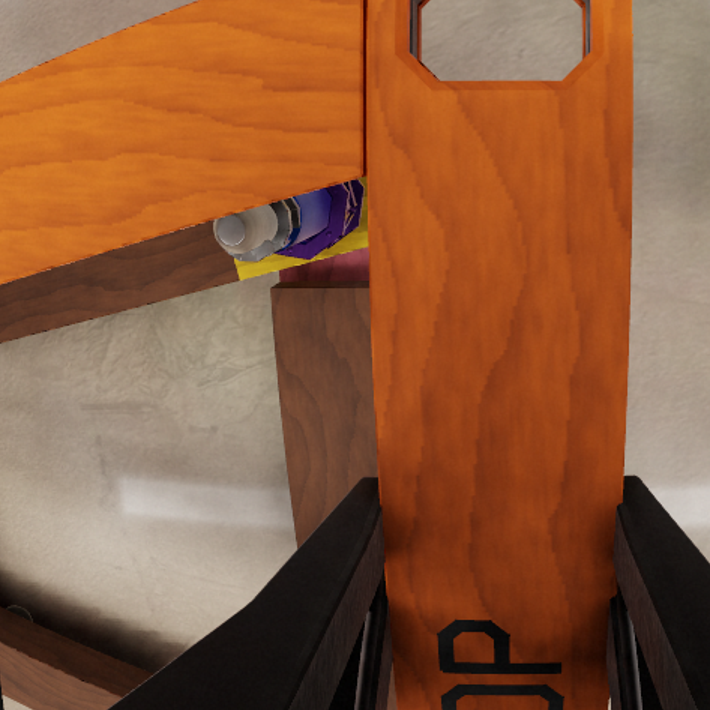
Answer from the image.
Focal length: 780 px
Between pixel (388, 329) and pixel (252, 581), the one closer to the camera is pixel (388, 329).
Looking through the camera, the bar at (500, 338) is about 8.8 cm away.
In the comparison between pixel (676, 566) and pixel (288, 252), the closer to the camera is pixel (676, 566).
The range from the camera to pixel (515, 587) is 9.7 cm.
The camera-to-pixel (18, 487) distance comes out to 24.2 cm.
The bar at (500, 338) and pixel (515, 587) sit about 3.4 cm from each other.
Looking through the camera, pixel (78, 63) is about 9.1 cm away.
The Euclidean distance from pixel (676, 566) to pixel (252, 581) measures 17.6 cm.
